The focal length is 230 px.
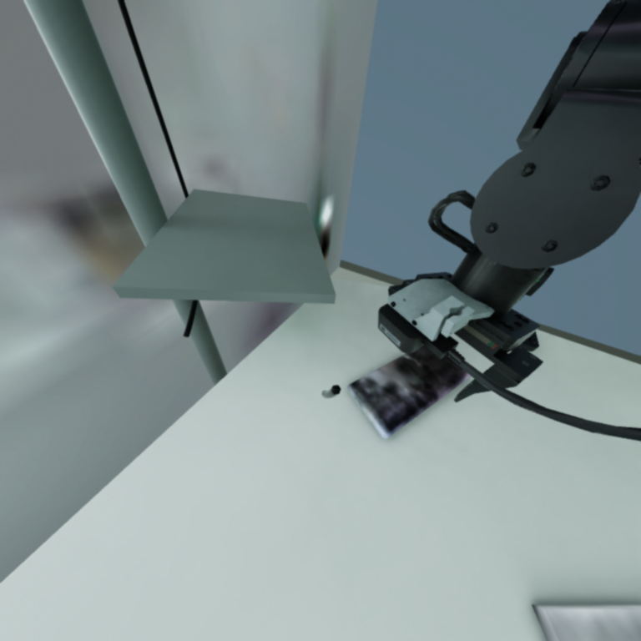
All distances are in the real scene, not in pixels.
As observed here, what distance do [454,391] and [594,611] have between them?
0.187m

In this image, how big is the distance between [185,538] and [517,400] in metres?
0.279

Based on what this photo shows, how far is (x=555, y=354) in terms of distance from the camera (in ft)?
1.236

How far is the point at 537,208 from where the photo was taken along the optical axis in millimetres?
108

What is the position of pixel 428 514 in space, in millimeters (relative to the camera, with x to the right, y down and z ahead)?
(103, 184, 216)

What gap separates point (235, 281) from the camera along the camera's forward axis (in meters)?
0.251

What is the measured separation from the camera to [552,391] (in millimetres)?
325

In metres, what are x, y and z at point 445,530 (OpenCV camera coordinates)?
(0.115, 0.193, 0.208)

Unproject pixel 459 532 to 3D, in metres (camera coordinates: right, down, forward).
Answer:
(0.127, 0.194, 0.208)

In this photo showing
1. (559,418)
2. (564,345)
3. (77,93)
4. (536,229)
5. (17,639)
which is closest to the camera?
(536,229)

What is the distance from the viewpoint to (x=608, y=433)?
0.404 feet

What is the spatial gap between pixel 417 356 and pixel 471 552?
206mm

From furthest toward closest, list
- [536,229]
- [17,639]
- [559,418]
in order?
1. [17,639]
2. [559,418]
3. [536,229]

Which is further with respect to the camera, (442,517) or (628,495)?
(628,495)

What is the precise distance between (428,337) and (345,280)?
1.104 ft

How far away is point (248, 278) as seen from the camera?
10.20 inches

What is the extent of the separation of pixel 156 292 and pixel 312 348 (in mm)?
208

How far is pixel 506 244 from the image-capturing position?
120 millimetres

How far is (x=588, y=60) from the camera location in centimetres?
12.6

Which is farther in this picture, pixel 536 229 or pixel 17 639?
pixel 17 639

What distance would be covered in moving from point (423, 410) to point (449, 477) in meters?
0.069

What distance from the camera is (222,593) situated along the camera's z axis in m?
0.173

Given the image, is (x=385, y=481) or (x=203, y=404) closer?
(x=385, y=481)
